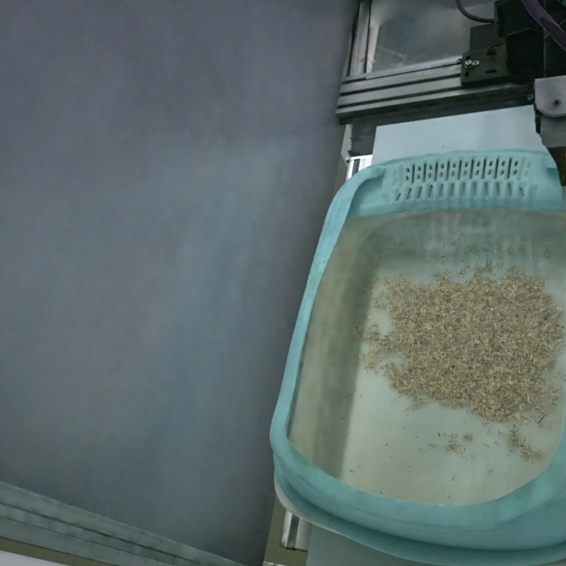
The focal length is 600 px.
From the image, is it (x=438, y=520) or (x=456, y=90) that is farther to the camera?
(x=456, y=90)

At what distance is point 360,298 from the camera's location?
2.672ft

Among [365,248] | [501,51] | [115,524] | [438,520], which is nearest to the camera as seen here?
[115,524]

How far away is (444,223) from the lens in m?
0.82

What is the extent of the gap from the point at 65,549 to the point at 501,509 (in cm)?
33.3

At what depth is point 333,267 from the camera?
0.78m

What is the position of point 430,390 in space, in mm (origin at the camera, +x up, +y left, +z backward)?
(-127, -175, -712)

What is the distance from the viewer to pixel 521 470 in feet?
2.08

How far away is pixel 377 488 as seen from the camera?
68.0cm

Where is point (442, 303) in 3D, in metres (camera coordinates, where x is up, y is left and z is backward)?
(-0.026, -0.202, -0.760)

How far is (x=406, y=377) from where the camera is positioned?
28.79 inches

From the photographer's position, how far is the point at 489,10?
1.02 metres

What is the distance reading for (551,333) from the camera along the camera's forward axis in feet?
2.27

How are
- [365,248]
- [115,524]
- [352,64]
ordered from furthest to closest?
1. [352,64]
2. [365,248]
3. [115,524]

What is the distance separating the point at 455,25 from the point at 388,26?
0.13 m

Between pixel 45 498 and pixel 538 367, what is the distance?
53.0cm

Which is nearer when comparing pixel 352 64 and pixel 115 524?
pixel 115 524

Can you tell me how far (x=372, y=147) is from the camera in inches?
38.67

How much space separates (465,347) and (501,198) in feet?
0.59

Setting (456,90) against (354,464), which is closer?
(354,464)

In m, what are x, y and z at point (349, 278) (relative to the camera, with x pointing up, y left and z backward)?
(0.006, -0.090, -0.817)

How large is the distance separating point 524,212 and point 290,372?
38.4cm

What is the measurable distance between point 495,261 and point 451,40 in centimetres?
45.5
